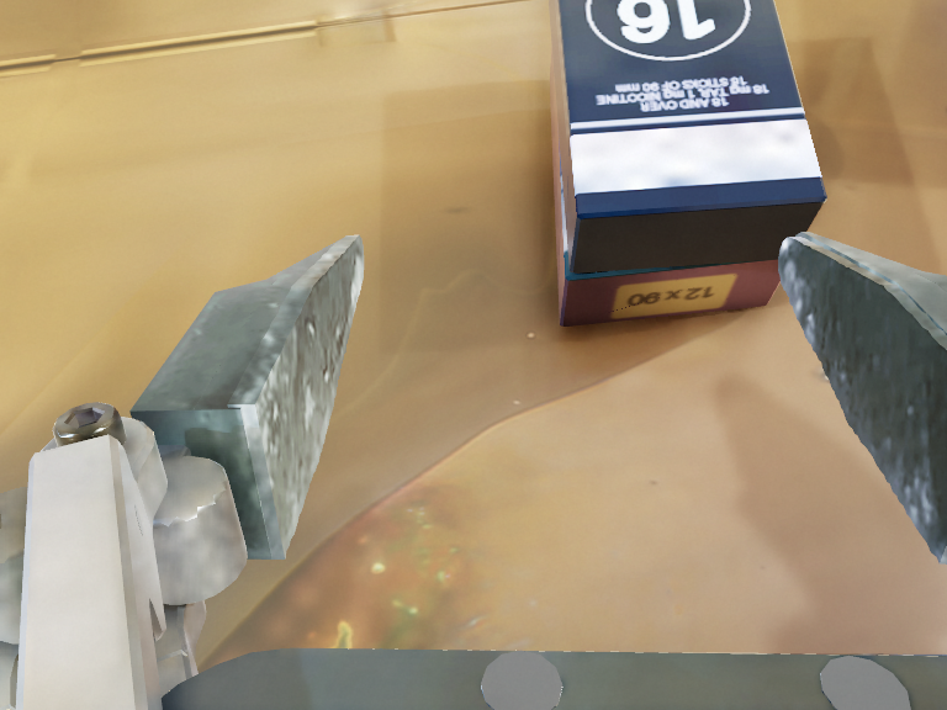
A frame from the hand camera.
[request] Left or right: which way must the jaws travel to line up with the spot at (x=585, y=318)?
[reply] Right
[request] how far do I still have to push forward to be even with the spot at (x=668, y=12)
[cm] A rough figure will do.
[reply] About 9 cm
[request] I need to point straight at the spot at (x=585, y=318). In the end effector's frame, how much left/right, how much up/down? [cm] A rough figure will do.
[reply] Right: 1 cm, down: 5 cm
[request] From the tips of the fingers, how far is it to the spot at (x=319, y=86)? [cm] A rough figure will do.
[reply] About 16 cm
